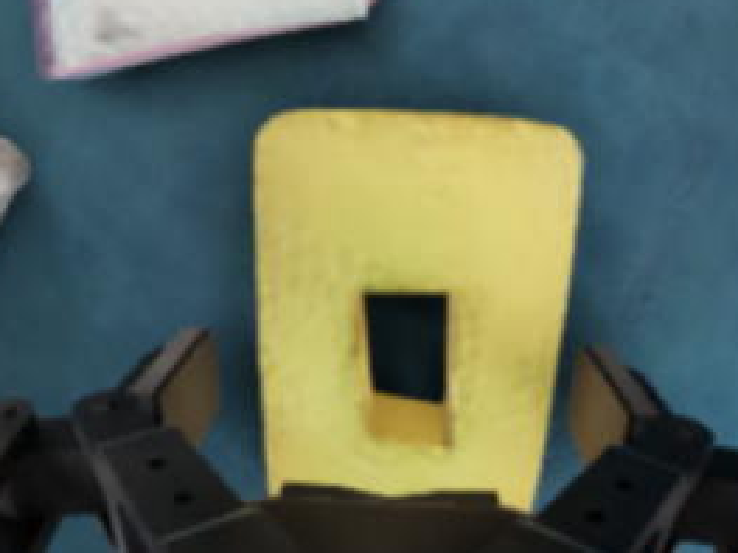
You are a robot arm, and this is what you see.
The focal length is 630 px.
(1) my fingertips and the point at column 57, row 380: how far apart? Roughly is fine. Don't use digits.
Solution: eleven centimetres
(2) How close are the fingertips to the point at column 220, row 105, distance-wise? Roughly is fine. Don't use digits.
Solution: eight centimetres
